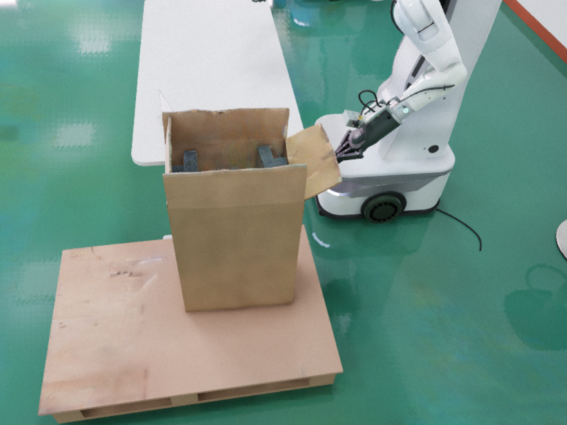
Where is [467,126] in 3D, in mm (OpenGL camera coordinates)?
(1041, 490, -2841)

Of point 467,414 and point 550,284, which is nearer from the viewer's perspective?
point 467,414

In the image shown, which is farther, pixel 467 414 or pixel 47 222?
pixel 47 222

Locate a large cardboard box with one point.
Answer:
[248,263]

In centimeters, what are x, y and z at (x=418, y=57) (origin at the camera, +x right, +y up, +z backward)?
(50.1, 57.6, -184.4)

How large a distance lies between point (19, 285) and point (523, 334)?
202.9 centimetres

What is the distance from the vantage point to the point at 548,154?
2713 mm

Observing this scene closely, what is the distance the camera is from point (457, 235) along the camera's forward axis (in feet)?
7.552

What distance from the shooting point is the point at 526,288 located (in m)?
2.127

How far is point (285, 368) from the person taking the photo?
5.570 ft

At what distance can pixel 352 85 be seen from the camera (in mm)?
3060

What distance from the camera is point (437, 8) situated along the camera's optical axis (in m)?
1.197

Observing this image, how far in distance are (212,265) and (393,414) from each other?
82.0cm

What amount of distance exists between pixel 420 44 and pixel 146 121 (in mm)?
980

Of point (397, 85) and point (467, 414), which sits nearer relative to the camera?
point (467, 414)

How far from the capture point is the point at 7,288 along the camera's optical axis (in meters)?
1.997

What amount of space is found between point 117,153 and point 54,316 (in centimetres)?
104.0

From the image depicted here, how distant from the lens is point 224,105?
6.012 feet
